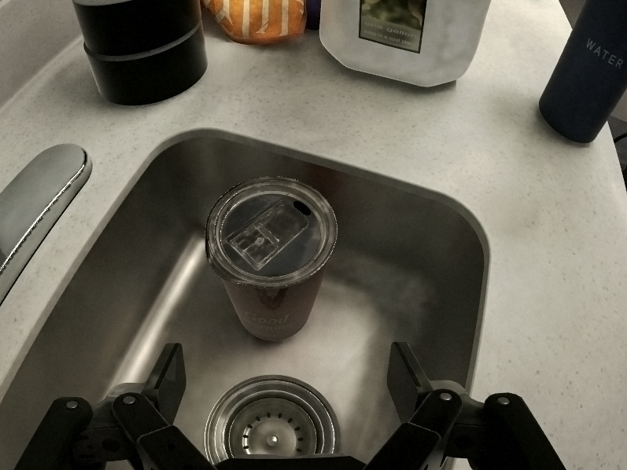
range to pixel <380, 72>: 353 millimeters
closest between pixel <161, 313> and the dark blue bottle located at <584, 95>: the dark blue bottle located at <584, 95>
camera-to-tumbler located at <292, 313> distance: 311 millimeters
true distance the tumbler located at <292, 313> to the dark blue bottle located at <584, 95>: 320 millimeters
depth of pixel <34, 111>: 324 millimeters
